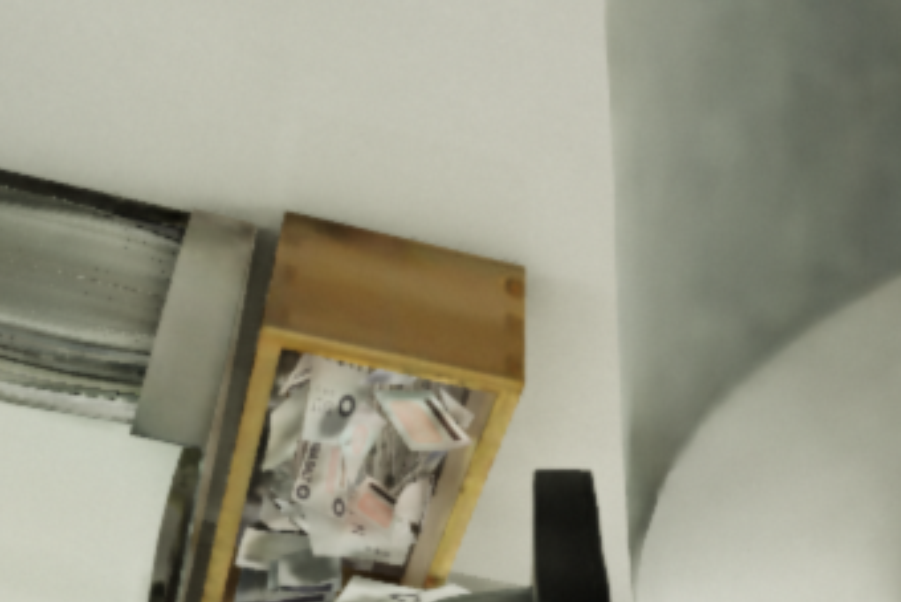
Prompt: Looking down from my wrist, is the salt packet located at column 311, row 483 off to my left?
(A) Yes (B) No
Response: A

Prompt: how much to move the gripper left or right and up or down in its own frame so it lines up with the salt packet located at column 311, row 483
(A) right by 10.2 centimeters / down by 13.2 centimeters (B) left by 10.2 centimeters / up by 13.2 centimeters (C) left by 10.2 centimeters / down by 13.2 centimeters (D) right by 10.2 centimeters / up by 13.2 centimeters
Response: C

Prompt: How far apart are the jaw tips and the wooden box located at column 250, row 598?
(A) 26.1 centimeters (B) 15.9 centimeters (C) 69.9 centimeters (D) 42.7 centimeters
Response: D

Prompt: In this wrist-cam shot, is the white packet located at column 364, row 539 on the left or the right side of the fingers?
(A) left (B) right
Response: A

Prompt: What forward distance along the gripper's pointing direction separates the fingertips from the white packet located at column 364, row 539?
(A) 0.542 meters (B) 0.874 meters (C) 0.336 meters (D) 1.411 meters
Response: C

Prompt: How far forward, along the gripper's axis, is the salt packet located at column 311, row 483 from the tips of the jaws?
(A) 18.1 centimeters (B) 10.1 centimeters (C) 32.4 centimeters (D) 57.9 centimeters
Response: C

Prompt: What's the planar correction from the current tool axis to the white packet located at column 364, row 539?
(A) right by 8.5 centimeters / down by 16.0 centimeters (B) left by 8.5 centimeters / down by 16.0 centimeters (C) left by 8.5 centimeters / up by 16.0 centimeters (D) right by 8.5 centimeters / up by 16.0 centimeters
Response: B

